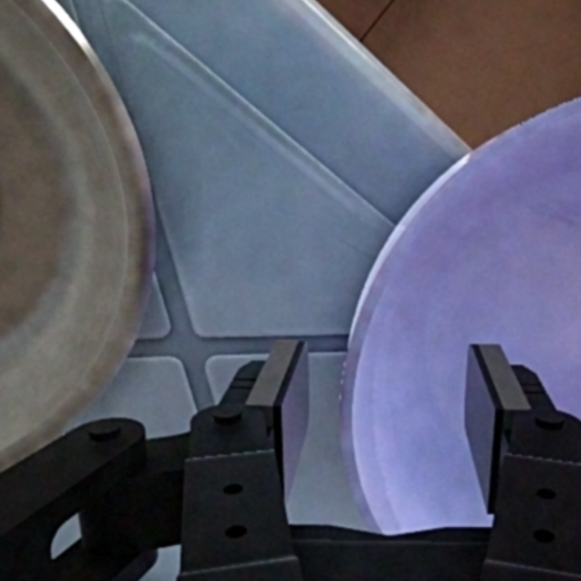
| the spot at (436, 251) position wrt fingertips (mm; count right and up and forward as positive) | 15, 18, 62 |
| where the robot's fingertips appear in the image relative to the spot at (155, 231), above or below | below |
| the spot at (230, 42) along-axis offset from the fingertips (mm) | 61 |
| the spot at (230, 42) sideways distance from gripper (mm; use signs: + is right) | -43 |
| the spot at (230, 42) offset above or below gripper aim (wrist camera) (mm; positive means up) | 77 |
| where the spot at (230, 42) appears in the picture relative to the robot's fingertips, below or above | above |
